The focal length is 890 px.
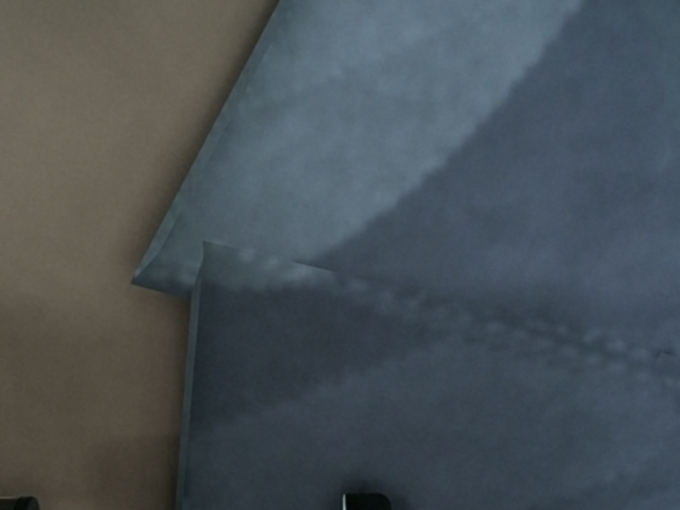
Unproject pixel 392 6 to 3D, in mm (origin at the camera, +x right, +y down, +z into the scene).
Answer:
(6, -26, 96)

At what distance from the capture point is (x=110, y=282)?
11.5 cm

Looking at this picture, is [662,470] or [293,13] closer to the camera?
[293,13]

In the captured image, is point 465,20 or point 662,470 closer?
point 465,20

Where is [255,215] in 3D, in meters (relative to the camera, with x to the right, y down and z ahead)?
(-0.010, -0.005, 0.105)

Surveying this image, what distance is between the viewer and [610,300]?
0.112m

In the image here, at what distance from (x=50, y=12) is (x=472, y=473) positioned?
0.258ft

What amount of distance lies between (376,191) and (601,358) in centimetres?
3.7

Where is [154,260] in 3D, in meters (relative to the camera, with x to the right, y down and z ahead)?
(-0.023, 0.001, 0.107)

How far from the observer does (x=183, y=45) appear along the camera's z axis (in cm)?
10.3

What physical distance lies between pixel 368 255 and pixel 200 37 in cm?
3.2

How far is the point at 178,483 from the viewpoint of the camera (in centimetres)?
12.2

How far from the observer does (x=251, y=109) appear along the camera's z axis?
0.100 m

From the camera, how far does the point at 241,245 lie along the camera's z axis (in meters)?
0.107

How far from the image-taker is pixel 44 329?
118 millimetres

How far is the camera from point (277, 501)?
122 millimetres

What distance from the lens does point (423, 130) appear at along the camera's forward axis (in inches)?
4.02

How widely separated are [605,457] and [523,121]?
0.048 m
